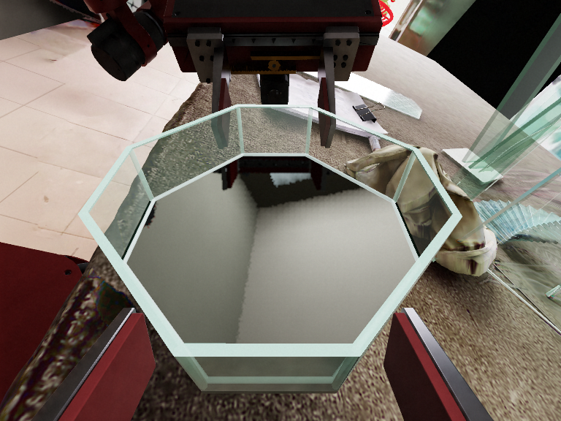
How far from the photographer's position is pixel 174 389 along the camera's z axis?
13.4 cm

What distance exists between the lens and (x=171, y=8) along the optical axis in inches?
8.03

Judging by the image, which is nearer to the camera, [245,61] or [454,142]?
[245,61]

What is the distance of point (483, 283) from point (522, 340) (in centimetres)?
5.7

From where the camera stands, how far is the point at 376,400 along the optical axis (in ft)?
0.546

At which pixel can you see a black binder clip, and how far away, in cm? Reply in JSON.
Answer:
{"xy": [368, 115], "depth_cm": 47.8}

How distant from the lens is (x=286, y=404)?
147 millimetres

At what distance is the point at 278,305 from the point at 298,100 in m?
0.374

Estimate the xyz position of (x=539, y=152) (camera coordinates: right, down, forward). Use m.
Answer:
(0.884, -0.198, 0.940)

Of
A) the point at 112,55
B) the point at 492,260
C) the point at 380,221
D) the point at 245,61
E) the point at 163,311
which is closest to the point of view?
the point at 163,311

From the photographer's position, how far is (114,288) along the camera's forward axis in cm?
15.5

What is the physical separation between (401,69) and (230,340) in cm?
124.1

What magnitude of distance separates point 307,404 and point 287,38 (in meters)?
0.242

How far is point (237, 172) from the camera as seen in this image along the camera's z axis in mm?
184

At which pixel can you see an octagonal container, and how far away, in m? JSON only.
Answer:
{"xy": [226, 292], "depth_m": 0.122}

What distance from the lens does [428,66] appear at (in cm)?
146.4

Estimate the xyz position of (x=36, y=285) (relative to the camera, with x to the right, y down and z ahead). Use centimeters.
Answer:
(-43.6, 13.4, 49.1)

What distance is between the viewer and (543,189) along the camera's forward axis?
63.3 cm

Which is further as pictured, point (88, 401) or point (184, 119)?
point (184, 119)
